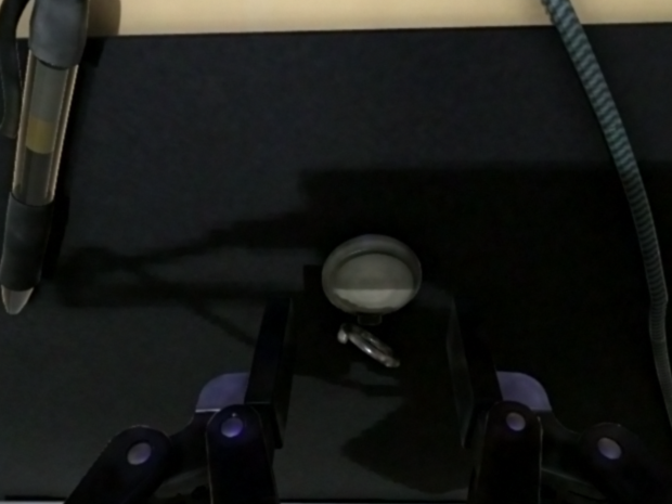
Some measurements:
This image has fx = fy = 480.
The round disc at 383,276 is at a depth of 6.1 inches.
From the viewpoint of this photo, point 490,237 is 6.1 inches away.
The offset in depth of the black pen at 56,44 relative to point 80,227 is -1.8 inches.
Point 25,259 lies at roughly 6.1 inches from the camera.
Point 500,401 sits 4.2 inches from the camera.
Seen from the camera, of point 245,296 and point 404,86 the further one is point 245,296.
